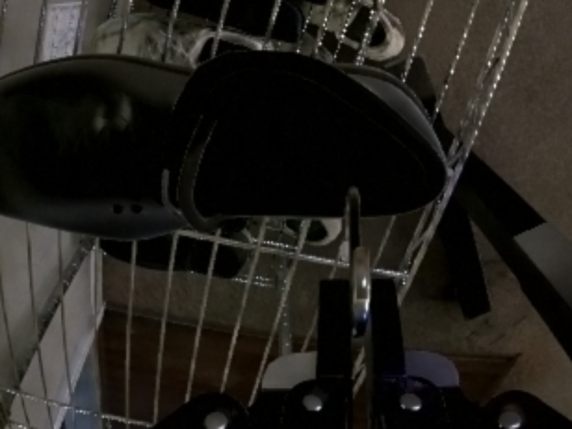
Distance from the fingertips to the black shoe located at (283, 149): 6.0 in.
